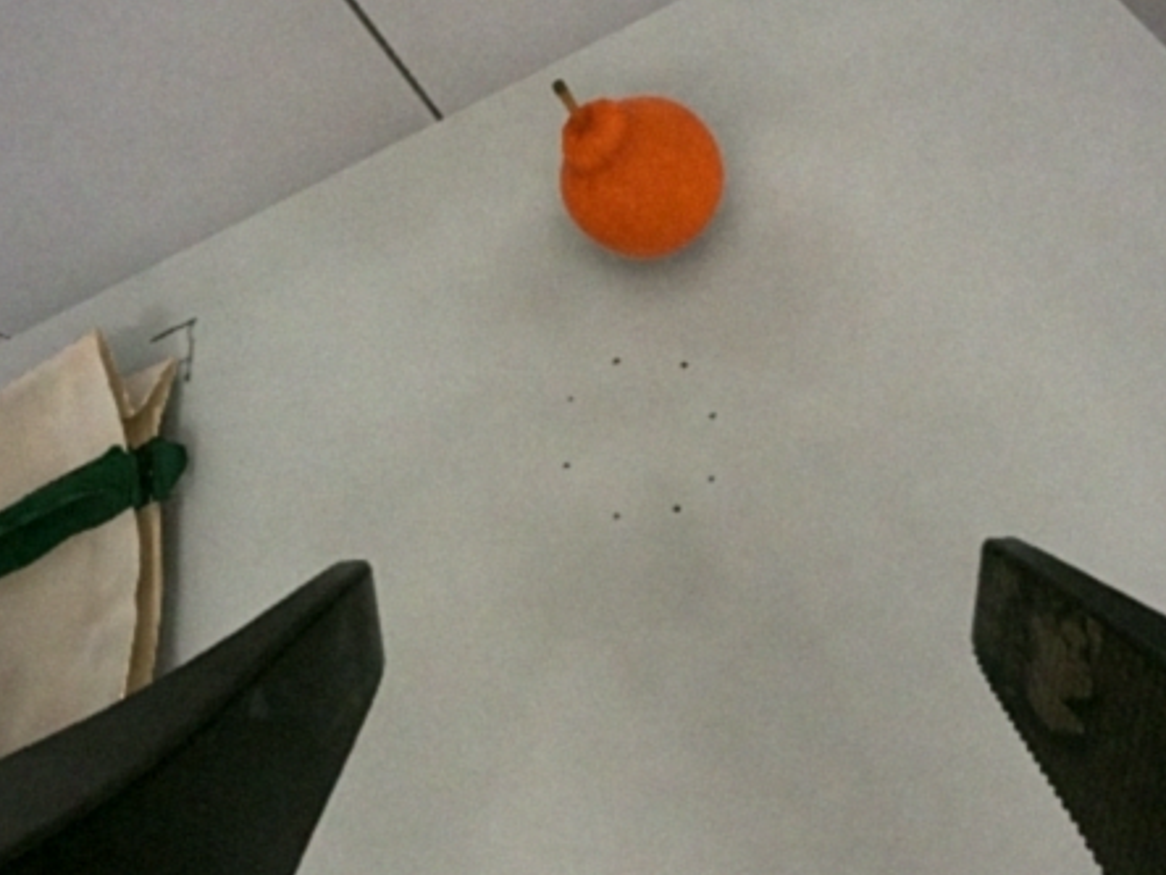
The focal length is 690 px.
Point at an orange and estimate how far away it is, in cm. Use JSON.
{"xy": [621, 201], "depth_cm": 31.5}
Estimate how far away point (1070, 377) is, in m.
0.284
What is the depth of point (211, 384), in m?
0.439
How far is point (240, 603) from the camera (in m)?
0.369
